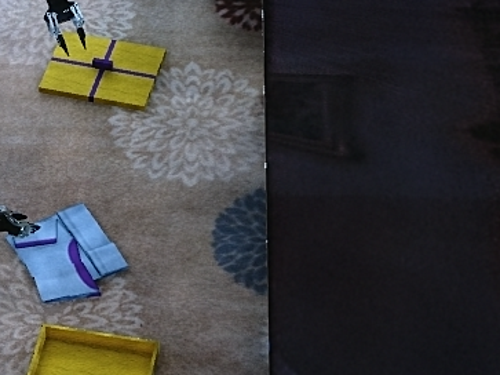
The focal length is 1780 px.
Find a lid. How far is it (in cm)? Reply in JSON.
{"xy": [83, 71], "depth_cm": 490.2}
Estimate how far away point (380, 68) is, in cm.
415.6
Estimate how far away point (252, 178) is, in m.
4.641
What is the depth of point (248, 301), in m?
4.372
